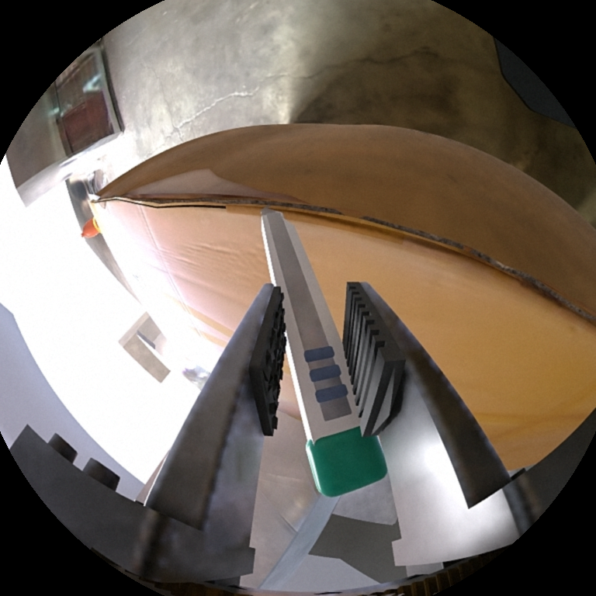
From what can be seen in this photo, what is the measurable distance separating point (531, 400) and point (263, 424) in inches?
11.19

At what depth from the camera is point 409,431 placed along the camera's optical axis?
0.03 m

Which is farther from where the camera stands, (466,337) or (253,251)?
(253,251)

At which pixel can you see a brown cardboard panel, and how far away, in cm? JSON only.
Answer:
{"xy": [506, 237], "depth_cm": 10.2}

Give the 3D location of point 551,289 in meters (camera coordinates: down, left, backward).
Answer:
(-0.006, -0.163, -0.077)

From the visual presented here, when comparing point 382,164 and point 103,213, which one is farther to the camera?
point 103,213

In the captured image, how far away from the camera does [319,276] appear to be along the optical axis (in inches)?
6.53

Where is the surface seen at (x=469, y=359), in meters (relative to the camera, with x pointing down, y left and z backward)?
(0.051, -0.143, -0.145)

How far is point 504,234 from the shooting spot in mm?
103

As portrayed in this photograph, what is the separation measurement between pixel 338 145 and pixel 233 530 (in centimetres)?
28.6

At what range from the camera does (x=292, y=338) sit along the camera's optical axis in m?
0.08

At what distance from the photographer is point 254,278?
204mm

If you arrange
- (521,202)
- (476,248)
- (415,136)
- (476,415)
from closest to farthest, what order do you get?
1. (476,248)
2. (521,202)
3. (476,415)
4. (415,136)

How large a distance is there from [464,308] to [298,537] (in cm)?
79.1

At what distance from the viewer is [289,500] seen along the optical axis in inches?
19.64

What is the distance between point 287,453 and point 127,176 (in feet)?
2.93

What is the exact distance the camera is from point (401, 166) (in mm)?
158

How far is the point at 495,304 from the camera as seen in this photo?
10.6cm
